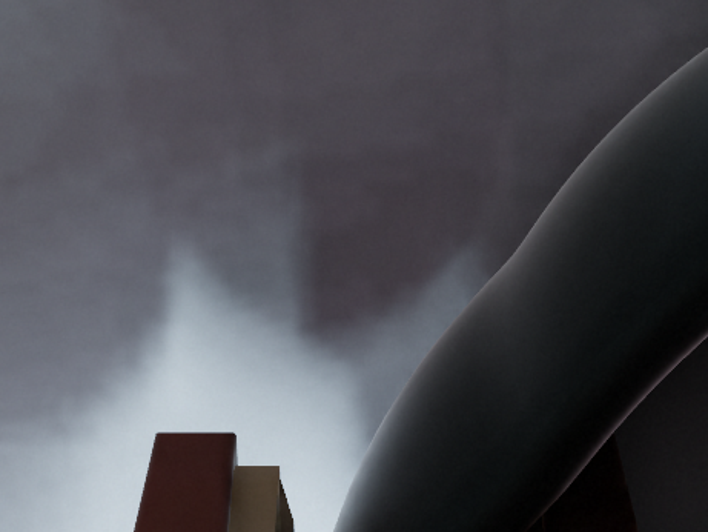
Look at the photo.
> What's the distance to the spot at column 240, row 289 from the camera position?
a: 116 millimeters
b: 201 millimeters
a
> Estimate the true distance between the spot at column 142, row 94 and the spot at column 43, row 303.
15 millimeters
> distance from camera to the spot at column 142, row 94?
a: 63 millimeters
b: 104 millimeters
b
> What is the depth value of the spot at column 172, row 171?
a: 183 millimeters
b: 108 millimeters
b
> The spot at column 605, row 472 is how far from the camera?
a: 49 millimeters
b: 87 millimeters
b
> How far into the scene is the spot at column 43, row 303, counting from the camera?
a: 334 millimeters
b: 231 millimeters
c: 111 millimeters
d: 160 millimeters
c
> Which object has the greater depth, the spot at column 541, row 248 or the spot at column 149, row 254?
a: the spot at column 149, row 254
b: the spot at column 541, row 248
a
